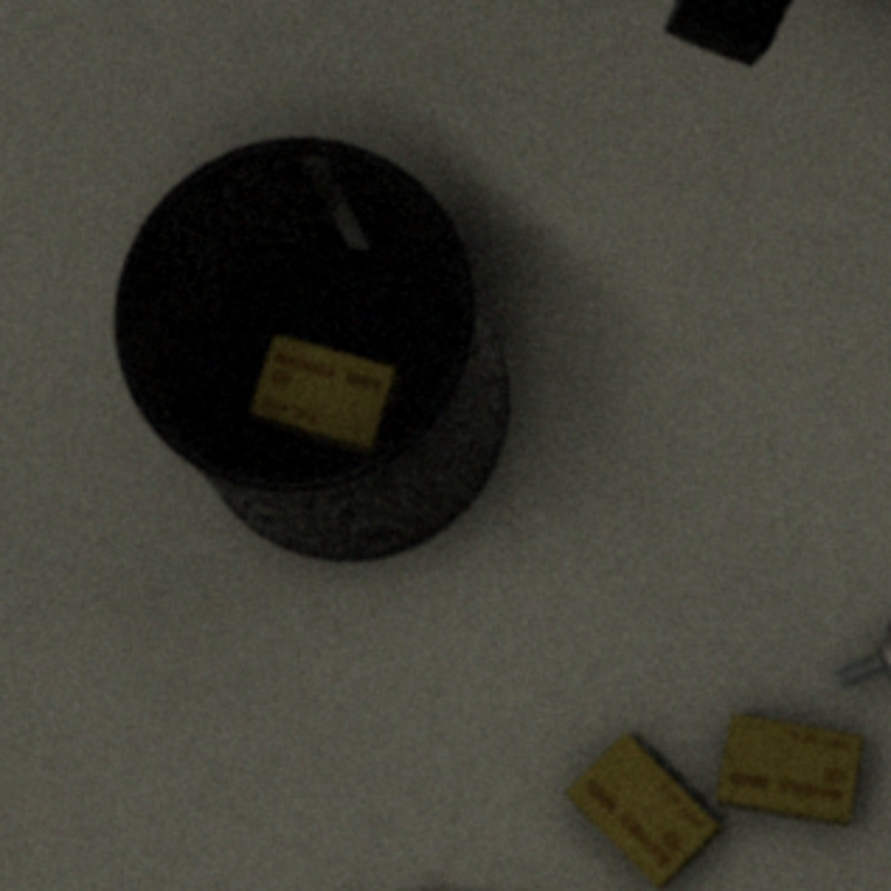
1. narrower than 2 inches, the yellow eraser near 675,822? (Y/N)
Y
2. Guess how far the black mesh pen holder is from the lens. I need it in inches. A rough figure will do.
It's about 42 inches away.
